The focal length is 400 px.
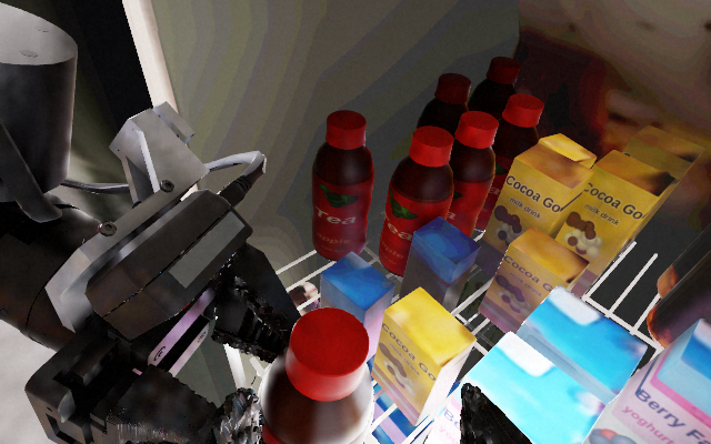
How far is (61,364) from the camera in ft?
0.45

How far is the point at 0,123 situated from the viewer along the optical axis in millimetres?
127

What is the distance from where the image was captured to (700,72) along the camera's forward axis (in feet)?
1.04

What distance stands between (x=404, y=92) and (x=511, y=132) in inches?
3.88

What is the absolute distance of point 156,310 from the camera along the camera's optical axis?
11.1cm

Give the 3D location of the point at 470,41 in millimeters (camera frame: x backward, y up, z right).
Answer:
(-378, 170, 108)

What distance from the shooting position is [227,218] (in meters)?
0.13

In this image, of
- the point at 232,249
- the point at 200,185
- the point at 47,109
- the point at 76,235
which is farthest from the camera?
the point at 200,185

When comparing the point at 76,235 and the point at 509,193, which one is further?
the point at 509,193

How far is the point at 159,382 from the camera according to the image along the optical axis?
14.6 cm

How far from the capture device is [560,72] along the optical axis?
0.42 metres

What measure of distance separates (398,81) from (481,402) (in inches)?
12.17

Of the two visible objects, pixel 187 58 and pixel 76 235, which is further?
pixel 187 58

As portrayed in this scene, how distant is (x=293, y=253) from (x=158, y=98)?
7.60 inches

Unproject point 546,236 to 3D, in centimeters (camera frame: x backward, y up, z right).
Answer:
(-29.2, -1.1, 13.8)

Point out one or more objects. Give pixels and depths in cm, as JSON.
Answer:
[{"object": "yellow carton", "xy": [432, 354], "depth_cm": 21.8}]

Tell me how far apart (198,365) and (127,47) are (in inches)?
16.03

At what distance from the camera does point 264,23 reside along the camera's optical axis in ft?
0.78
